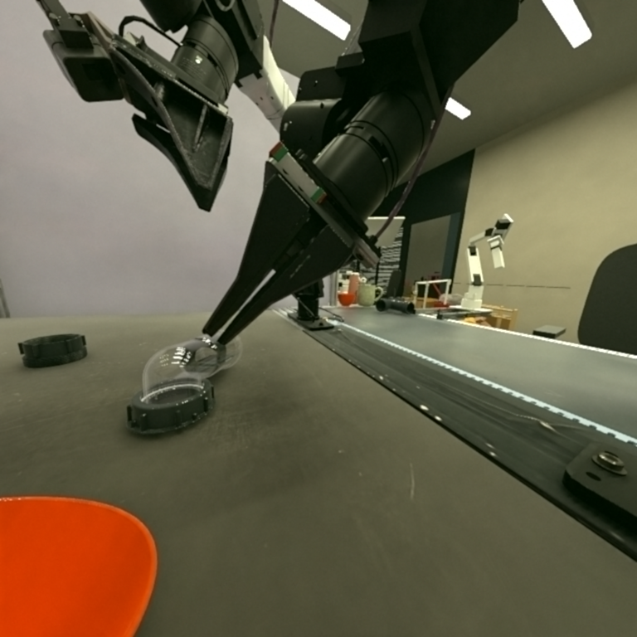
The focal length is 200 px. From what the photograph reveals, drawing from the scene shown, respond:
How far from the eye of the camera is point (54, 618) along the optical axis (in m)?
0.070

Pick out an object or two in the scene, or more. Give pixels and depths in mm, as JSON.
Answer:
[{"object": "dark grey pipe ring", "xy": [69, 352], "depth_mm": 283}, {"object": "dark grey pipe tee", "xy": [394, 303], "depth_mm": 845}, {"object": "green mug", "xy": [362, 294], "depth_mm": 981}]

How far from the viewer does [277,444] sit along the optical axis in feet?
0.528

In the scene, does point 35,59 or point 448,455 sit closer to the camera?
point 448,455

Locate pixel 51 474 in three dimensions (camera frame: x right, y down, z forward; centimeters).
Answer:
(-17.2, 10.1, 13.0)

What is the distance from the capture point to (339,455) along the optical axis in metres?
0.153

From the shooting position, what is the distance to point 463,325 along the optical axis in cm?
64.1

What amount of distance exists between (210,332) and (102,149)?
2.902ft

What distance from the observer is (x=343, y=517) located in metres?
0.114

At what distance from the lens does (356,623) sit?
79 millimetres

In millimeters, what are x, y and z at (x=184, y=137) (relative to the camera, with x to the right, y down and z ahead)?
(-139, -189, 211)

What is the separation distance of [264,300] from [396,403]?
196 millimetres

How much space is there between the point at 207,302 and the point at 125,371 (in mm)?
540

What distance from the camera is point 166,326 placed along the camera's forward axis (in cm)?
49.5

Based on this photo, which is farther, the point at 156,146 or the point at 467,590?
the point at 156,146

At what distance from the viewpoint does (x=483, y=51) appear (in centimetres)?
14.1

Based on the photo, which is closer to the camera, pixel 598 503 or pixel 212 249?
pixel 598 503

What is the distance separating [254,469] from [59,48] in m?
0.401
